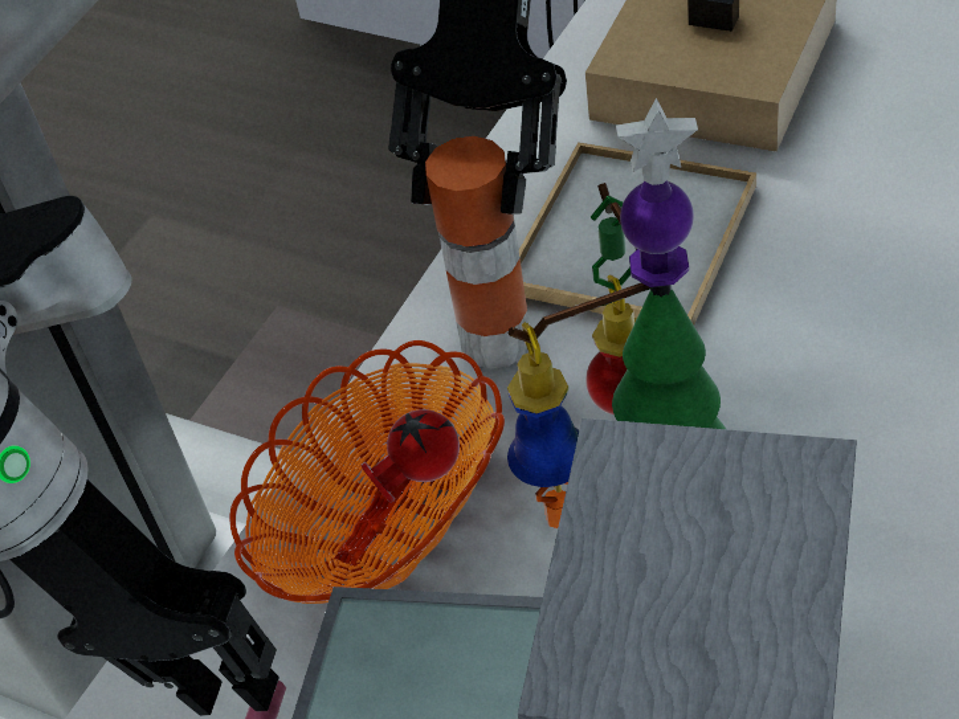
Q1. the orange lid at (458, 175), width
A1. Around 3.9 cm.

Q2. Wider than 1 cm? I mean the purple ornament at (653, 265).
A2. Yes.

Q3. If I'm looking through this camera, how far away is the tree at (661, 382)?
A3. Around 72.9 cm.

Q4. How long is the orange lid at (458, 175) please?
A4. Around 5.7 cm.

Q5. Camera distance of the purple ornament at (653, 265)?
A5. Around 68.4 cm.

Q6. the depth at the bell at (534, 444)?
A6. Around 74.4 cm.

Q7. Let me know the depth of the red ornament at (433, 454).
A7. Around 82.9 cm.

